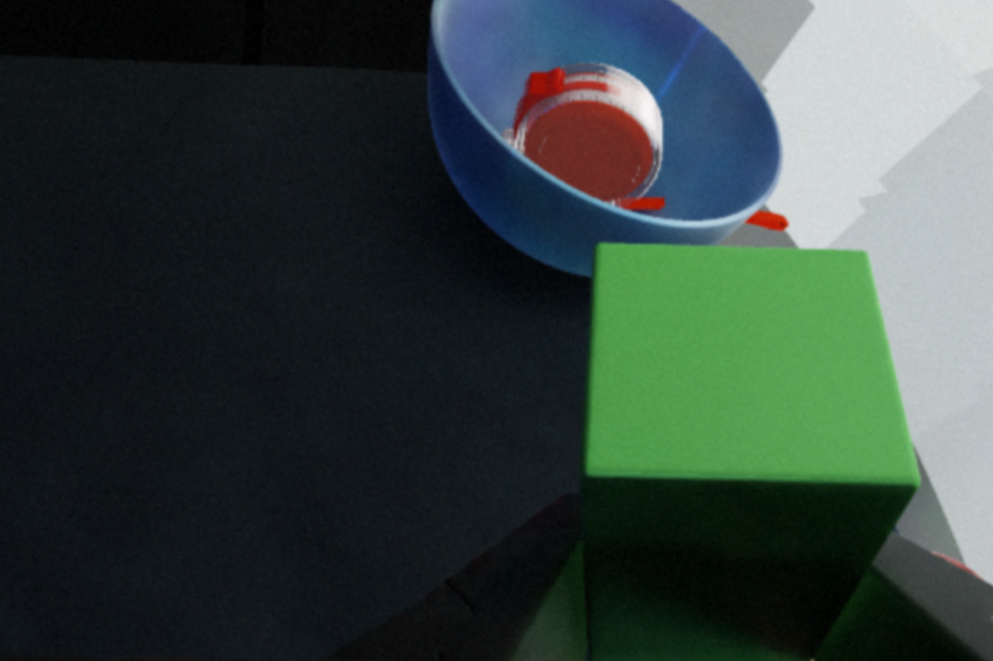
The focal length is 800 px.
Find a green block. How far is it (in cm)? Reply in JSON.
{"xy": [767, 529], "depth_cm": 7.2}
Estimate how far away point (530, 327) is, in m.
0.327
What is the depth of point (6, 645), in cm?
20.5
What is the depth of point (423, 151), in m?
0.352
